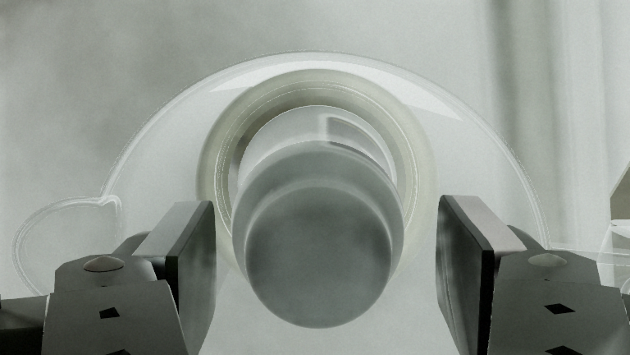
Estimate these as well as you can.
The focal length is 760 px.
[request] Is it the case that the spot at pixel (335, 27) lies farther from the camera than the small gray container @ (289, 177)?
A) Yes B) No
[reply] A) Yes
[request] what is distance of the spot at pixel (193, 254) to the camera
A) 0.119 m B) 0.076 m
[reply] A) 0.119 m
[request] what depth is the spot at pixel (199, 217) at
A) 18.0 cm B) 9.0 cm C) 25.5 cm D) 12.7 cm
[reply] D) 12.7 cm
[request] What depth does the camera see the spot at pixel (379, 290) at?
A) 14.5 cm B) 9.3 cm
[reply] A) 14.5 cm
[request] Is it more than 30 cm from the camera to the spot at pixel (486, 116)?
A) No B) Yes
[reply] A) No
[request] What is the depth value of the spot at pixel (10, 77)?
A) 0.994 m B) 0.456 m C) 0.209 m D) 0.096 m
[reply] C) 0.209 m
